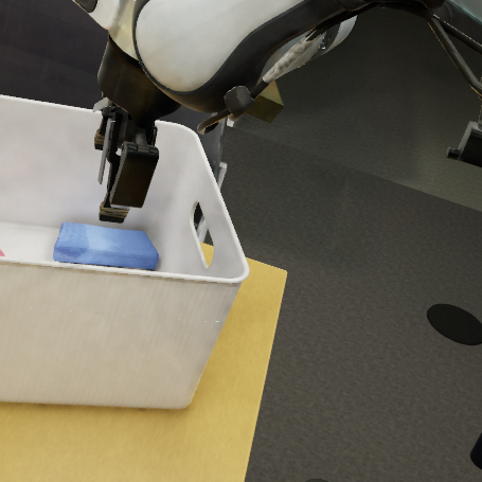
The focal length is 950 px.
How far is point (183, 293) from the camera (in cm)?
81.2
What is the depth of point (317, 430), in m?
2.469
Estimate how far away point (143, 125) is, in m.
0.786
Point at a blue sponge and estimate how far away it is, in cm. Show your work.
Position in the image: (74, 245)
Opposite edges: (56, 241), (155, 249)
Size in the image = √((155 − 56)² + (249 − 241)²) = 99 px
Real size ≈ 11.0 cm
Distance = focal length × real size / size in the image = 950 × 11.0 / 99 = 105.6 cm
